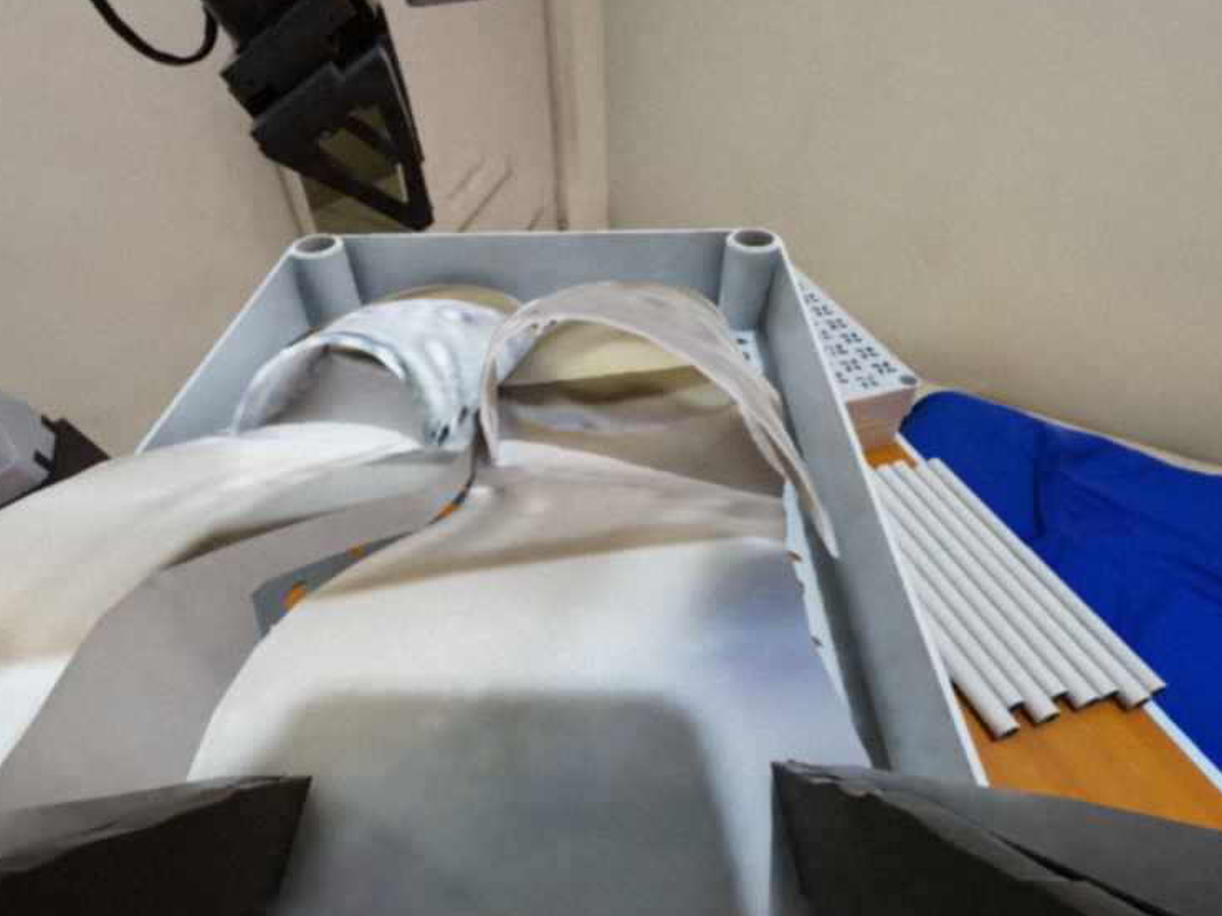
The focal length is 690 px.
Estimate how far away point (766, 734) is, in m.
0.07
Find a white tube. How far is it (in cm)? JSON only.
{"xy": [921, 539], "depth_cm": 56.8}
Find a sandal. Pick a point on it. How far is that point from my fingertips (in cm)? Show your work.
Where the fingertips would meet: at (554, 795), depth: about 8.7 cm
Sandal: at (500, 898), depth: about 5.5 cm
Ahead = object depth - fingertip depth = 5.5 - 8.7 = -3.2 cm
Right of the fingertips: about -0.3 cm
Down from the fingertips: about -0.5 cm
Distance = sqrt(ahead^2 + right^2 + down^2) = sqrt((-3.2)^2 + (-0.3)^2 + (-0.5)^2) = 3.3 cm
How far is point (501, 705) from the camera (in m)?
0.07
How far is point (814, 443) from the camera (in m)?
0.21
